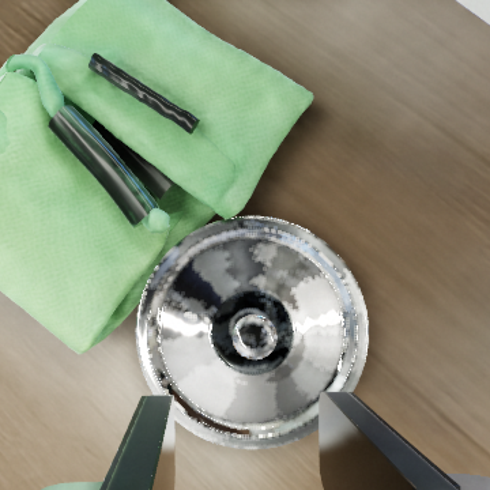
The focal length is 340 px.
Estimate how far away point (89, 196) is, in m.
0.138
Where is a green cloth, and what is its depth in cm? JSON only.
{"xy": [101, 172], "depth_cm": 12.8}
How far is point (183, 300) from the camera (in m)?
0.146
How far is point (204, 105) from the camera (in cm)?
13.4
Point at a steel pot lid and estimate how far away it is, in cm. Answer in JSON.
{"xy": [202, 345], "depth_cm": 14.3}
